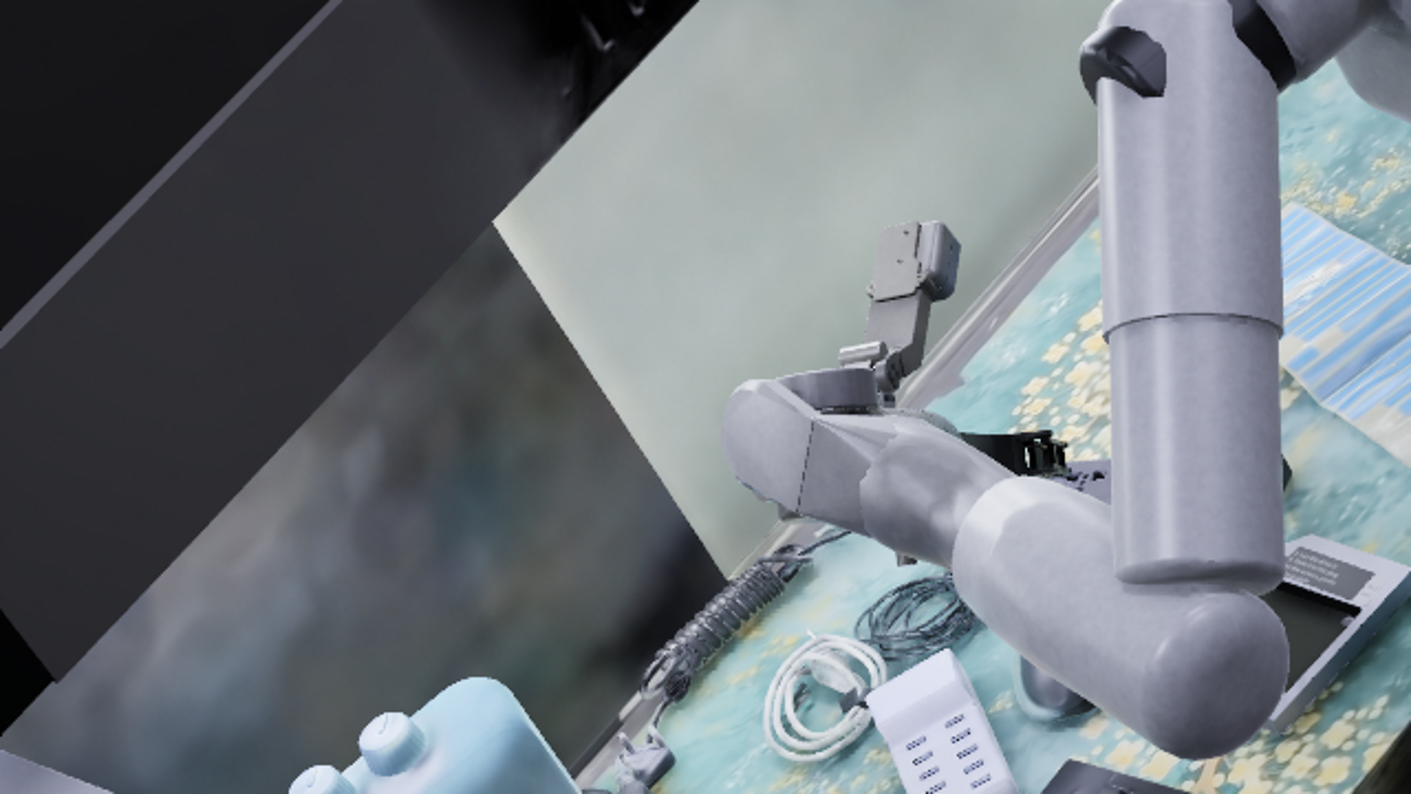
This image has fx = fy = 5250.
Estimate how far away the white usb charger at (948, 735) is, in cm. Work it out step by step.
Physical size ≈ 5.9 cm
Edge pixels: (895, 760), (987, 718)
Size in pixels = √((987 − 895)² + (760 − 718)²) = 101 px
Depth = focal length × physical size / size in pixels = 5250 × 5.9 / 101 = 306.7 cm
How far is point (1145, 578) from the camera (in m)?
2.55
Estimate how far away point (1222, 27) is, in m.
2.59
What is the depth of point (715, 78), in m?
3.27
